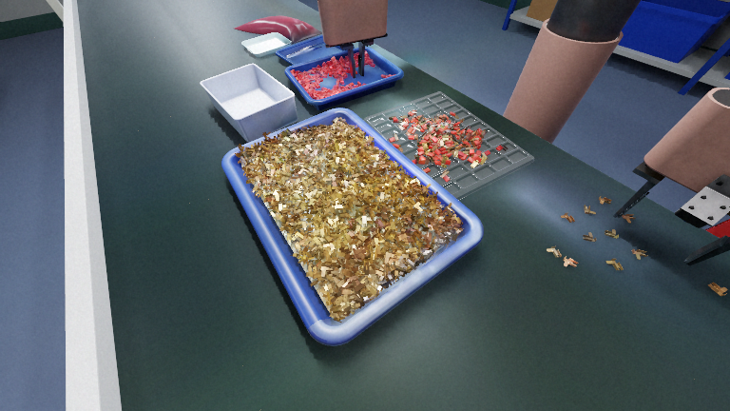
[INFO] distance between the clear plastic tray at <438, 101> and the plastic tub at <254, 107>: 41.8 centimetres
[INFO] farther object (the spot at <100, 233> | the clear plastic tray at <438, 101>): The clear plastic tray at <438, 101>
[INFO] larger camera distance the spot at <350, 155> or the plastic tub at <254, 107>: The plastic tub at <254, 107>
[INFO] farther one between the spot at <347, 327> and the spot at <444, 254>: The spot at <444, 254>
[INFO] closer: the spot at <298, 68> or the spot at <643, 174>: The spot at <643, 174>
